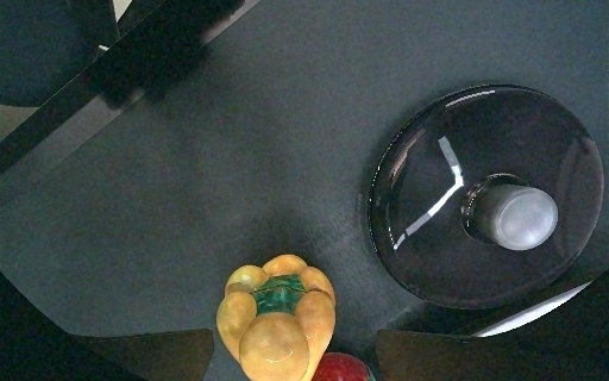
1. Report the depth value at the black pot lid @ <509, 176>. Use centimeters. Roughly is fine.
11 centimeters
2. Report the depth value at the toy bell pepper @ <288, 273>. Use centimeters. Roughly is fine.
12 centimeters
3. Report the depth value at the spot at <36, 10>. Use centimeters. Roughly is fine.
36 centimeters
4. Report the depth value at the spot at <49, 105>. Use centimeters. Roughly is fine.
12 centimeters
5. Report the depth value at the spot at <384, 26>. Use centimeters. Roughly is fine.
11 centimeters
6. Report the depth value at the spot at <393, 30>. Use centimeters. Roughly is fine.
11 centimeters
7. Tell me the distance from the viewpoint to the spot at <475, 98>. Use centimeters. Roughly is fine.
11 centimeters
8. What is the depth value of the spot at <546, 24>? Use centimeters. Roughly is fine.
12 centimeters
